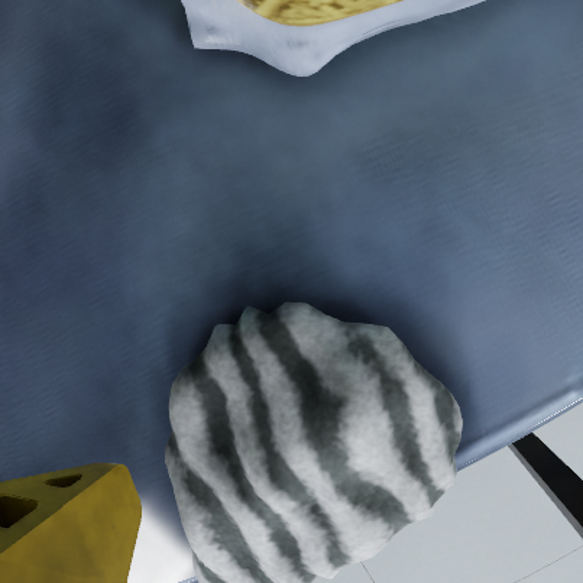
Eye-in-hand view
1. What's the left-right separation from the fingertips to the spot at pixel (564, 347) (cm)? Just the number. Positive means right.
6.0
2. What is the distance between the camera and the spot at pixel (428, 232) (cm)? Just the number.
15.8
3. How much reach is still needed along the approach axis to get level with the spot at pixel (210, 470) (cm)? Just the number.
3.6
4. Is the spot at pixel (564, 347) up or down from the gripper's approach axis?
down
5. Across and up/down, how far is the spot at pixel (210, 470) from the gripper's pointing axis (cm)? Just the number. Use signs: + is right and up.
-4.5, -3.1
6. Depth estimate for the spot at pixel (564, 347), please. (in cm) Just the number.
15.7
